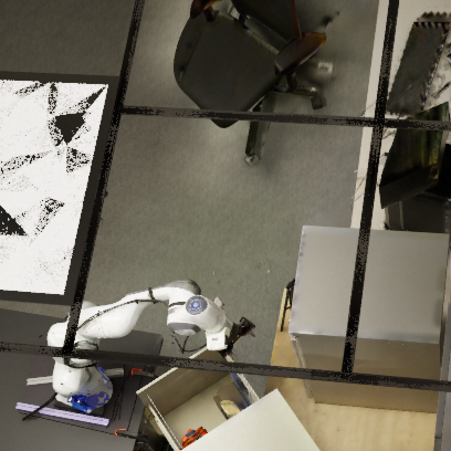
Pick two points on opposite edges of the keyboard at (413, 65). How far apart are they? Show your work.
Physical size ≈ 15.0 cm
Endpoints: (401, 61), (435, 72)
Size in pixels = √((435 − 401)² + (72 − 61)²) = 36 px
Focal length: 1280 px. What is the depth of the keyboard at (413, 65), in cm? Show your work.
Depth = focal length × physical size / size in pixels = 1280 × 15.0 / 36 = 533.3 cm
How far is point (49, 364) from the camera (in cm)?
502.6
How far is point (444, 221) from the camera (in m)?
4.79
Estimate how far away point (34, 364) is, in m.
5.04
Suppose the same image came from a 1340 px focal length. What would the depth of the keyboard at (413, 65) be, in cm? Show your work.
Depth = focal length × physical size / size in pixels = 1340 × 15.0 / 36 = 558.3 cm
